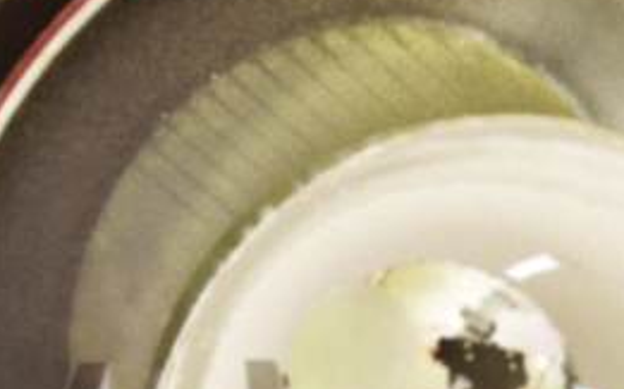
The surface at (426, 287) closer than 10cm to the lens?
no

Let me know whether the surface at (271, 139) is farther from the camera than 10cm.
yes

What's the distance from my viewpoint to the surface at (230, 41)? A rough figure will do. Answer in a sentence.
I'd estimate 21cm.

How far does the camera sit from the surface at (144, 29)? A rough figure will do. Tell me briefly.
20cm, roughly.

